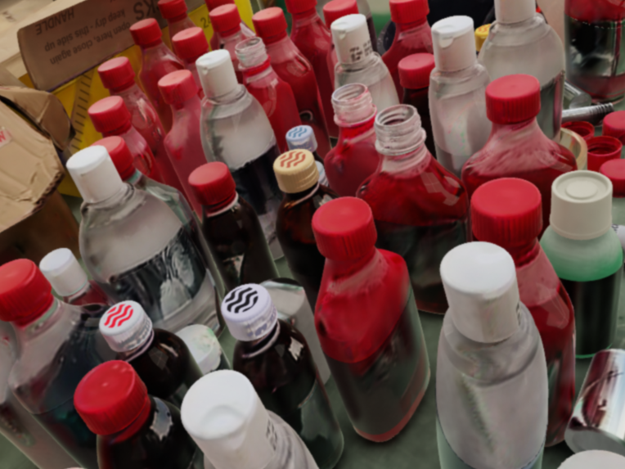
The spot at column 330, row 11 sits 0.521 meters from the camera.
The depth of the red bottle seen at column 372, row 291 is 0.302 meters.
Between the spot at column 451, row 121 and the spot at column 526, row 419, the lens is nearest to the spot at column 526, row 419.
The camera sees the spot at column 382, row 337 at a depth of 0.314 meters.
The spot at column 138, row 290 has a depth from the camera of 0.397 meters.
